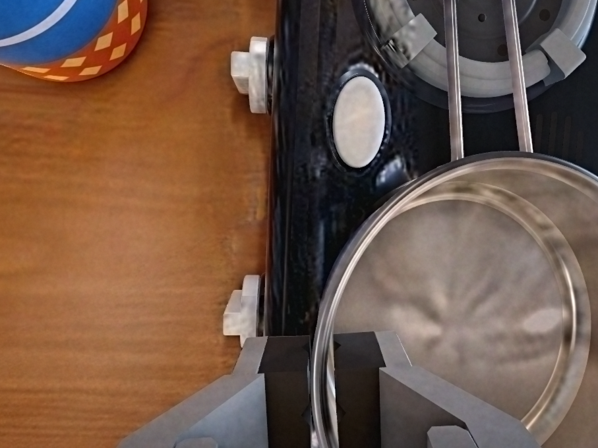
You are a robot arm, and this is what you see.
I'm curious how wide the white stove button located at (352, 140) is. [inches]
~0.7in.
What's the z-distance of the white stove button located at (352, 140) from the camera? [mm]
~116mm.
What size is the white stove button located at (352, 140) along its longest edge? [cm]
~2.9cm.
